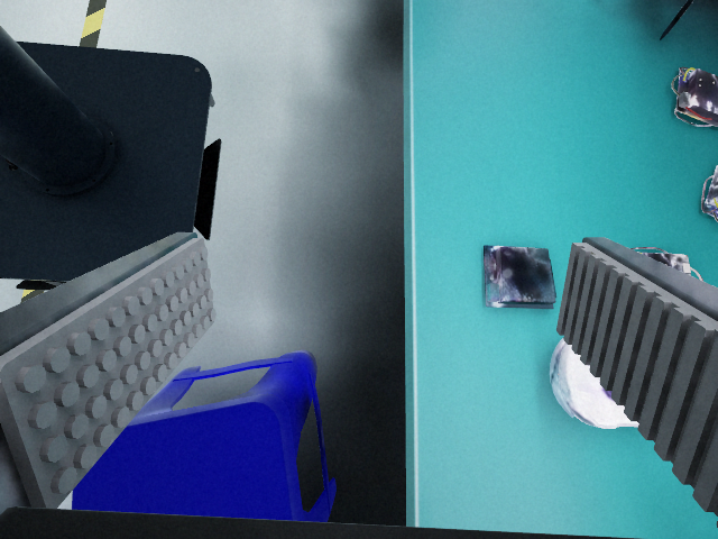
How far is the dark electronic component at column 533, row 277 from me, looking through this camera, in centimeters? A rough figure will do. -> 32 centimeters
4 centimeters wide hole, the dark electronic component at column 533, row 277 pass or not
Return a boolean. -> false
